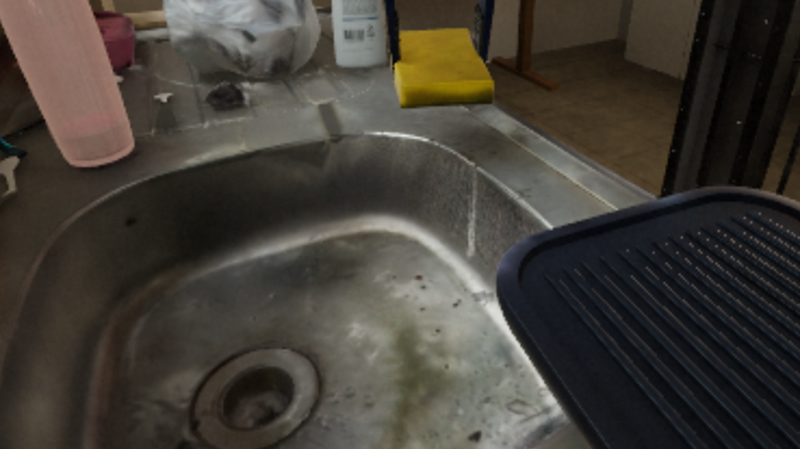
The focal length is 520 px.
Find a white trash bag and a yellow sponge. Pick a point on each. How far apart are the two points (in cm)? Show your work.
White trash bag: at (248, 14), depth ≈ 62.0 cm
Yellow sponge: at (421, 68), depth ≈ 40.1 cm
Gap in the image plane ≈ 23.7 cm
Depth gap = 62.0 − 40.1 = 21.9 cm
Straight-line distance = √(gap in the image plane² + depth gap²) = √(23.7² + 21.9²) = 32.3 cm
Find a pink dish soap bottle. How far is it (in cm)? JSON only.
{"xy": [48, 14], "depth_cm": 40.8}
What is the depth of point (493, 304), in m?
0.450
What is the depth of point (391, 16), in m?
0.383
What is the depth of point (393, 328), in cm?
43.7
